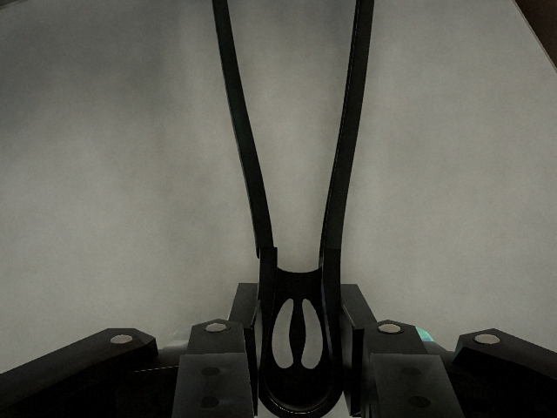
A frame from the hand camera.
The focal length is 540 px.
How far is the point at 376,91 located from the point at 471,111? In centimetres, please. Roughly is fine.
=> 4 centimetres
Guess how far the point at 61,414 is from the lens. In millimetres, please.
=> 92 millimetres
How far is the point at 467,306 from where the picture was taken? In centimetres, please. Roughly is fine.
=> 18 centimetres
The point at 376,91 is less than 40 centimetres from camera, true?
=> yes
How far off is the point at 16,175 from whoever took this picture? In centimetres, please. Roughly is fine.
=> 20 centimetres
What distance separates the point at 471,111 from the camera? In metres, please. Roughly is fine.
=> 0.20 metres
